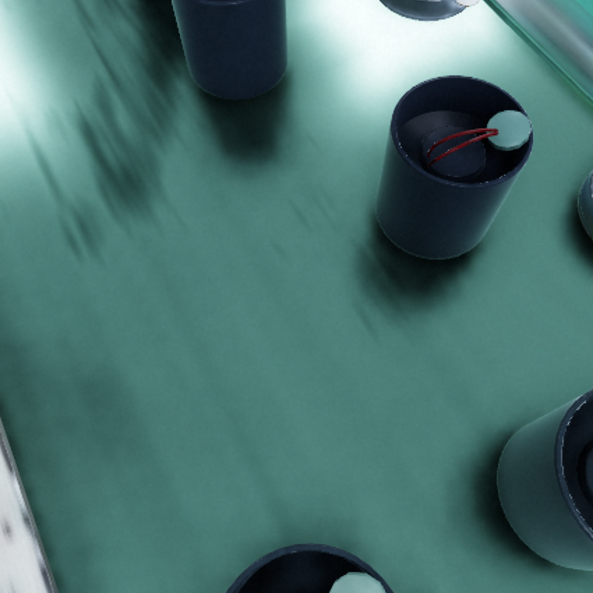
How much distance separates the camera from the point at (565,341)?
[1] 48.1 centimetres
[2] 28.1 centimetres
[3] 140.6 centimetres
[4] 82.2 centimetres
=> [2] 28.1 centimetres
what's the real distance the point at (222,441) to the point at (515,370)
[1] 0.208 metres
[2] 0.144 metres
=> [2] 0.144 metres
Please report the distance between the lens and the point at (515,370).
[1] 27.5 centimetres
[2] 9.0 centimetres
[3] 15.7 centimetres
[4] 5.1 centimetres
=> [1] 27.5 centimetres
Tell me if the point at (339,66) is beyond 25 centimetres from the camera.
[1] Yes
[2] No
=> [1] Yes
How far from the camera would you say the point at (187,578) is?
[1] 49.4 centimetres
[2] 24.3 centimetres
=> [2] 24.3 centimetres
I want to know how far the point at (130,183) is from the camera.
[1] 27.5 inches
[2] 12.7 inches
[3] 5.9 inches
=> [2] 12.7 inches
